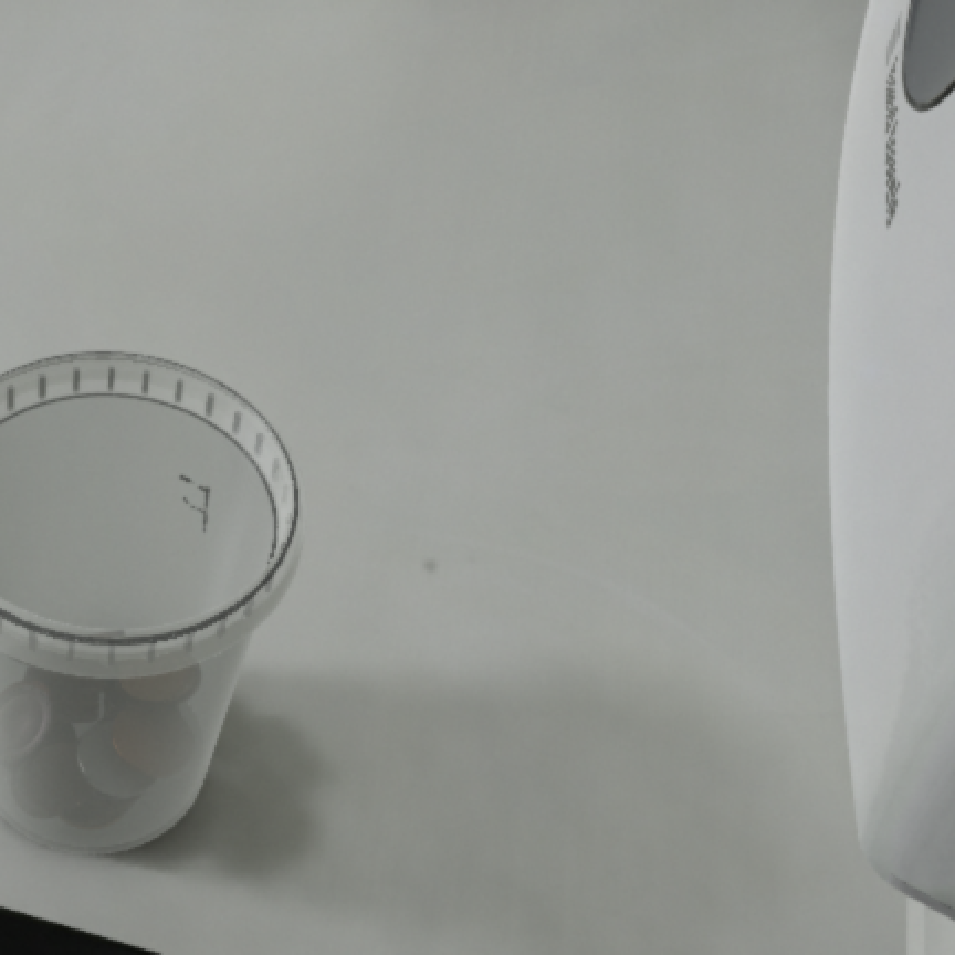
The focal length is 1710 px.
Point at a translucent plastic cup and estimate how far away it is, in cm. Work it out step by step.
Position in the image: (140, 589)
Endpoints: (62, 356), (192, 802)
Size in the image = √((192 − 62)² + (802 − 356)²) = 465 px
Real size ≈ 14.3 cm
Distance = focal length × real size / size in the image = 1710 × 14.3 / 465 = 52.6 cm
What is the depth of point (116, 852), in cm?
52.9
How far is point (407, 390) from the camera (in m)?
0.67
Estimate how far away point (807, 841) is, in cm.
55.8
